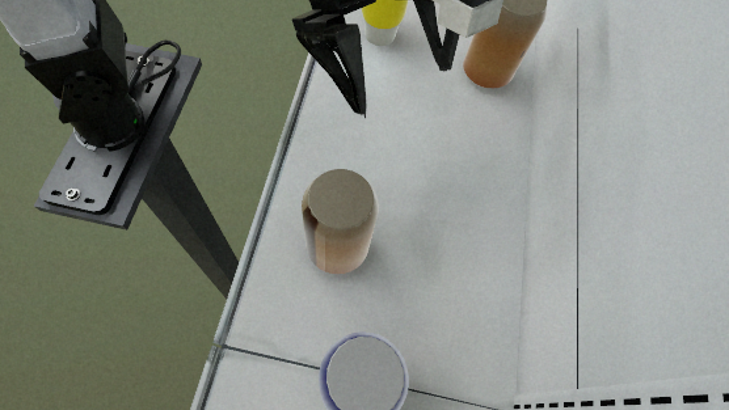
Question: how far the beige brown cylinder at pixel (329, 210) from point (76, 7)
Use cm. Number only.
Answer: 24.5

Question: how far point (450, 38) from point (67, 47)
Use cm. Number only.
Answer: 30.6

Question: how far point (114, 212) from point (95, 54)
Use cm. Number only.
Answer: 16.7

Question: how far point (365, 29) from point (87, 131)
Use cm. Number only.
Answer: 34.5

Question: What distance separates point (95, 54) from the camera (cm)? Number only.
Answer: 36.5

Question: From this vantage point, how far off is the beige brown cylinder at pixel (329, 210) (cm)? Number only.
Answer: 37.3

